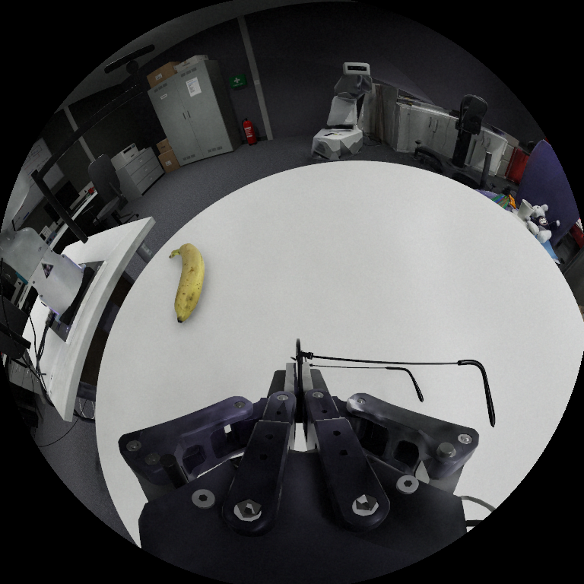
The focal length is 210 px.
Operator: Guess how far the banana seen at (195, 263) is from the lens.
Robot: around 0.323 m
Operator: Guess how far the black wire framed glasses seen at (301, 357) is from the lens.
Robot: around 0.098 m
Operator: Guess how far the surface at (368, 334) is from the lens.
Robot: around 0.250 m
